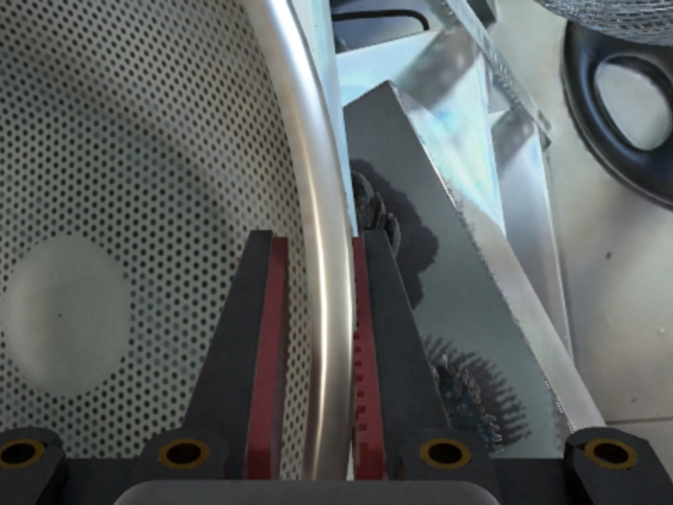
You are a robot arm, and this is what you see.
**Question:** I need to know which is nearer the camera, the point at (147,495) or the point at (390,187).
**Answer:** The point at (147,495).

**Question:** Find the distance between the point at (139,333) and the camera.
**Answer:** 0.281 meters.

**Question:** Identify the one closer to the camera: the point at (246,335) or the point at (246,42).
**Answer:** The point at (246,335).

